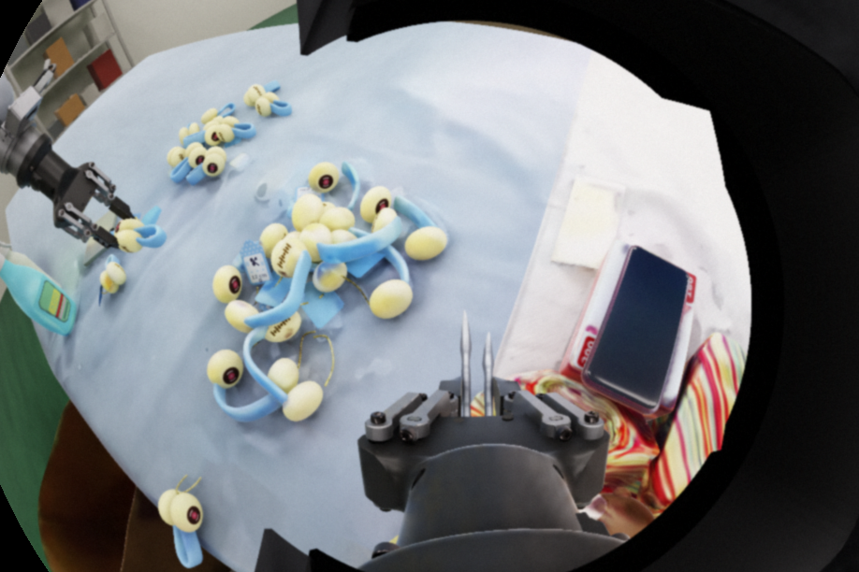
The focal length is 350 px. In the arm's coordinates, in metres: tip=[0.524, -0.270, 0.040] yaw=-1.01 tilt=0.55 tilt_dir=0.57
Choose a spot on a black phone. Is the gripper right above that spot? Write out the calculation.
Black phone: pixel (625, 328)
Spot straight below the gripper: (474, 404)
Offset right in the image ≈ 0.131 m
Offset up in the image ≈ 0.050 m
Image right, in the arm's axes = (cos(yaw), sin(yaw)) = (cos(-1.01), sin(-1.01)) = (0.532, -0.847)
Image up, in the arm's axes = (-sin(yaw), cos(yaw)) = (0.847, 0.532)
Move = offset right · image right + offset up · image up = 0.131 · (0.532, -0.847) + 0.050 · (0.847, 0.532) = (0.112, -0.084) m
New position = tip + move = (0.524, -0.270) + (0.112, -0.084) = (0.636, -0.354) m
Length of the move = √(0.112² + (-0.084)²) = 0.140 m
Lined up (within 0.02 m)? 0.140 ≥ 0.02, so no
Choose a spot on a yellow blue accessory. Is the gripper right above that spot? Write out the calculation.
Yellow blue accessory: pixel (283, 259)
Spot straight below the gripper: (474, 404)
Offset right in the image ≈ -0.202 m
Offset up in the image ≈ 0.130 m
Image right, in the arm's axes = (cos(yaw), sin(yaw)) = (cos(-1.01), sin(-1.01)) = (0.532, -0.847)
Image up, in the arm's axes = (-sin(yaw), cos(yaw)) = (0.847, 0.532)
Move = offset right · image right + offset up · image up = -0.202 · (0.532, -0.847) + 0.130 · (0.847, 0.532) = (0.003, 0.240) m
New position = tip + move = (0.524, -0.270) + (0.003, 0.240) = (0.527, -0.030) m
Length of the move = √(0.003² + 0.240²) = 0.240 m
Lined up (within 0.02 m)? 0.240 ≥ 0.02, so no
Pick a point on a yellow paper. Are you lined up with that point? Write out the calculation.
Yellow paper: pixel (578, 225)
Spot straight below the gripper: (474, 404)
Offset right in the image ≈ 0.133 m
Offset up in the image ≈ 0.219 m
Image right, in the arm's axes = (cos(yaw), sin(yaw)) = (cos(-1.01), sin(-1.01)) = (0.532, -0.847)
Image up, in the arm's axes = (-sin(yaw), cos(yaw)) = (0.847, 0.532)
Move = offset right · image right + offset up · image up = 0.133 · (0.532, -0.847) + 0.219 · (0.847, 0.532) = (0.256, 0.004) m
New position = tip + move = (0.524, -0.270) + (0.256, 0.004) = (0.780, -0.266) m
Length of the move = √(0.256² + 0.004²) = 0.256 m
Lined up (within 0.02 m)? 0.256 ≥ 0.02, so no
